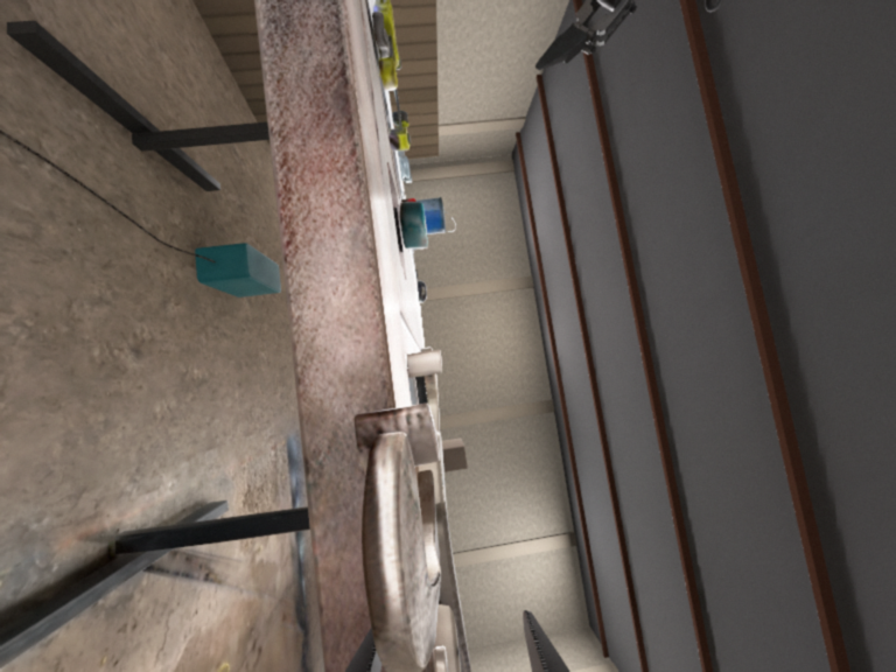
[request] What is the teal tape measure's position relative to the fingertips, in the tool frame?
A. left 0.05 m / down 0.23 m / forward 0.32 m
B. left 0.05 m / up 0.23 m / forward 0.32 m
C. right 0.05 m / down 0.23 m / forward 0.32 m
D. right 0.05 m / up 0.23 m / forward 0.32 m
[reply] B
[request] How much more forward travel do the fingers need to be level with the spot at pixel (x=326, y=250)? Roughly is fine.
[reply] 0.06 m
[request] Camera distance of the spot at pixel (x=291, y=90)?
A. 0.60 m
B. 0.33 m
C. 0.18 m
[reply] C
[request] How far are the pincers' tips from the spot at pixel (x=326, y=335)?
A. 0.07 m
B. 0.13 m
[reply] B
[request] From the hand camera, give the spot at pixel (x=326, y=250)'s vertical offset from the gripper centerline.
A. up 0.14 m
B. down 0.14 m
[reply] A
[request] On which side, left or right, of the fingers is the spot at pixel (x=326, y=250)?
A. left
B. right
[reply] A
